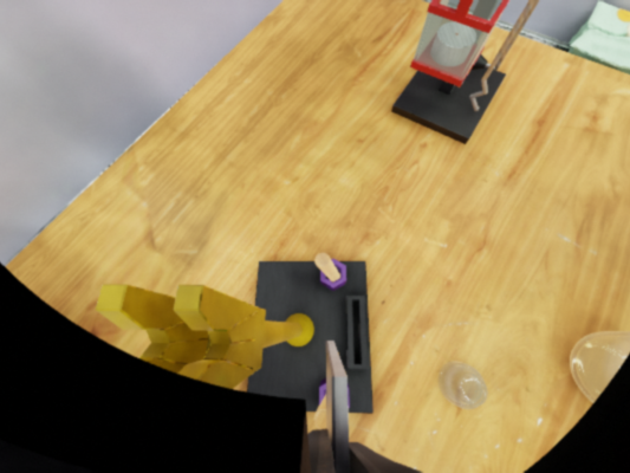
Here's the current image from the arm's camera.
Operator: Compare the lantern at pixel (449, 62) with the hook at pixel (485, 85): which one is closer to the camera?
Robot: lantern
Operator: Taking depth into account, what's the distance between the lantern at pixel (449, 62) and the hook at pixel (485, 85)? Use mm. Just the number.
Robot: 126
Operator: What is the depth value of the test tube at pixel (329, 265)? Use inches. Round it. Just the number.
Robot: 8
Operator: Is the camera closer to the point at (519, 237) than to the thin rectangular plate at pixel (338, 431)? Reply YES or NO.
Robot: NO.
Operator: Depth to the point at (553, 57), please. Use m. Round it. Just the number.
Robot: 0.37
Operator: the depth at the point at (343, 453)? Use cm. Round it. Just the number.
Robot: 7
